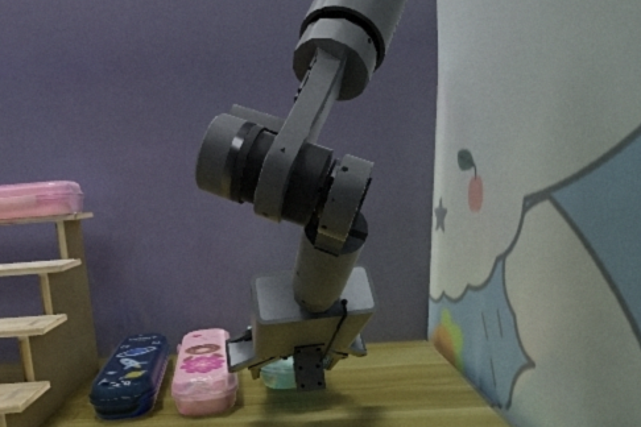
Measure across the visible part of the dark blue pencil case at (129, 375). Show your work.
Real span: about 7.6 cm
Opposite edges: (102, 367), (160, 386)
Span in the image = sqrt((160 - 102)^2 + (386 - 367)^2) = 61 px
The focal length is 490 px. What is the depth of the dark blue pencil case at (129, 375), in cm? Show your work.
Depth = focal length * real span / span in the image = 490 * 7.6 / 61 = 61.0 cm
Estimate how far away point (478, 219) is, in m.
0.560
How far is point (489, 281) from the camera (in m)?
0.534
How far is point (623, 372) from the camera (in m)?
0.333
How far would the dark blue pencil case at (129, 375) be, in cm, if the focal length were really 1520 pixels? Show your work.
Depth = focal length * real span / span in the image = 1520 * 7.6 / 61 = 189.4 cm
